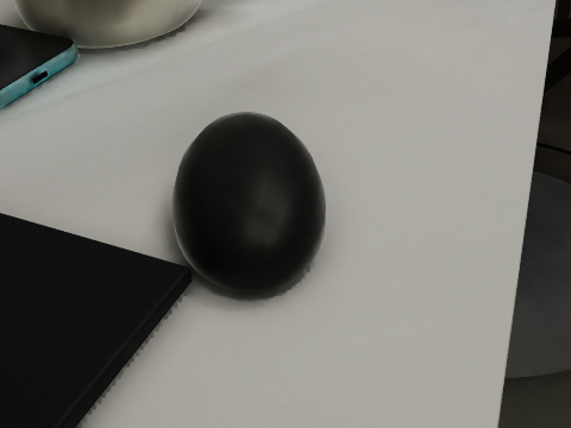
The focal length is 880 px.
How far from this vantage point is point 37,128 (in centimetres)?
43.5

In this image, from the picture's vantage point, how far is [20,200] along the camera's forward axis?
383mm

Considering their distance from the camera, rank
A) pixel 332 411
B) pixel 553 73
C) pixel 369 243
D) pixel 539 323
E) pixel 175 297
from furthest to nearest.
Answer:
1. pixel 553 73
2. pixel 539 323
3. pixel 369 243
4. pixel 175 297
5. pixel 332 411

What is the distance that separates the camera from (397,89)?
0.46m

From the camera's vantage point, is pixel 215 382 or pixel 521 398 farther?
pixel 521 398

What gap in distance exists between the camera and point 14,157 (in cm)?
41.3

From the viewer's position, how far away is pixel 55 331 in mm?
299

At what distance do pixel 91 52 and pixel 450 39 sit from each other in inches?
8.11

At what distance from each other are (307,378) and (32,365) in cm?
8.9

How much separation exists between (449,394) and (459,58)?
0.819ft

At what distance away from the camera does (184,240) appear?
0.33 metres

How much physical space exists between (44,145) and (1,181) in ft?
0.11

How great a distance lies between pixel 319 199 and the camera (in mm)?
343

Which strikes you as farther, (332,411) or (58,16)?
(58,16)

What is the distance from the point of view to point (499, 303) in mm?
317

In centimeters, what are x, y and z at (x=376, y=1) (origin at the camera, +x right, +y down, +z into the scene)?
(5.7, -13.3, 55.4)

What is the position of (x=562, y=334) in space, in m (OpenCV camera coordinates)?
(0.419, 0.183, 1.342)
